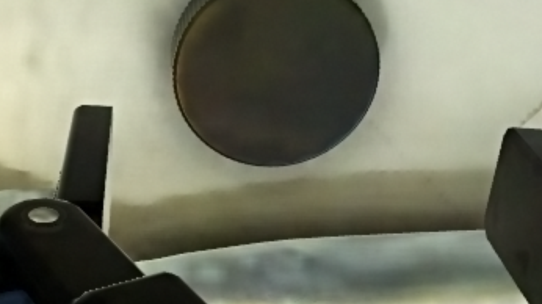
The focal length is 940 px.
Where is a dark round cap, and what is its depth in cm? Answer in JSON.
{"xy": [265, 60], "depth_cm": 22.7}
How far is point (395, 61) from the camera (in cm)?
24.2
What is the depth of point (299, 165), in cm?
25.3
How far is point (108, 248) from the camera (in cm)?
11.2
